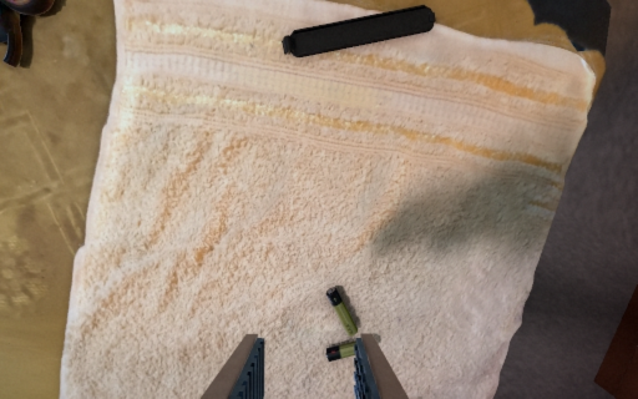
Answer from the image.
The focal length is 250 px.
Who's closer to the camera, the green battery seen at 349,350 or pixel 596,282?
The green battery seen at 349,350.
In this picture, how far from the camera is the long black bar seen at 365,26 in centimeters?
Approx. 18.7cm.
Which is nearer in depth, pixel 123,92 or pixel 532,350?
Pixel 123,92.
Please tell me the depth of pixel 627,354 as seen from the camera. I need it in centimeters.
Approx. 111.2cm.
